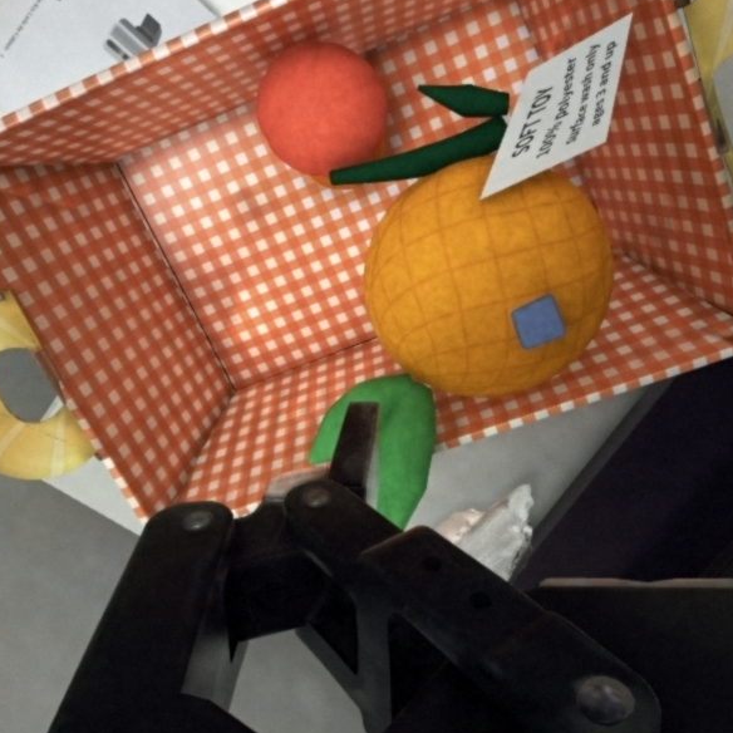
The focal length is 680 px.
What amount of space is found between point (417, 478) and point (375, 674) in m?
0.151

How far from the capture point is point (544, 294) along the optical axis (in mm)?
225

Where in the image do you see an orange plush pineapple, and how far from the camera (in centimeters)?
(447,296), 22.8 centimeters

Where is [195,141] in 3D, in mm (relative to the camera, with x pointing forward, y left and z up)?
(325, 82, 108)

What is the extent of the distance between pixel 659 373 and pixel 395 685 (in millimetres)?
198

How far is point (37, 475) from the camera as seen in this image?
287mm

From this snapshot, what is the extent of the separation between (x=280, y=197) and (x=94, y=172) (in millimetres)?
85

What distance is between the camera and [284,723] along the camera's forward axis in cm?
48.3

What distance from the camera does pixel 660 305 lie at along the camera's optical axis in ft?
0.936

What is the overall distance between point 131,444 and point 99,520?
248 millimetres

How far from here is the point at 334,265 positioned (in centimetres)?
34.7

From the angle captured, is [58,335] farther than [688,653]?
Yes

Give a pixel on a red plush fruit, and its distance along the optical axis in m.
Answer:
(324, 103), 0.246 m

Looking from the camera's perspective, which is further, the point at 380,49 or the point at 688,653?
the point at 380,49

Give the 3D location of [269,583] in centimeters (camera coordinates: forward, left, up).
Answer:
(11.3, 1.5, -3.5)

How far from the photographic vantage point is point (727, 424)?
35.6 centimetres

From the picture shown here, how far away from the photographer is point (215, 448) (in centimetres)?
34.1

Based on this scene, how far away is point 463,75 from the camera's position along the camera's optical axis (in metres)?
0.304
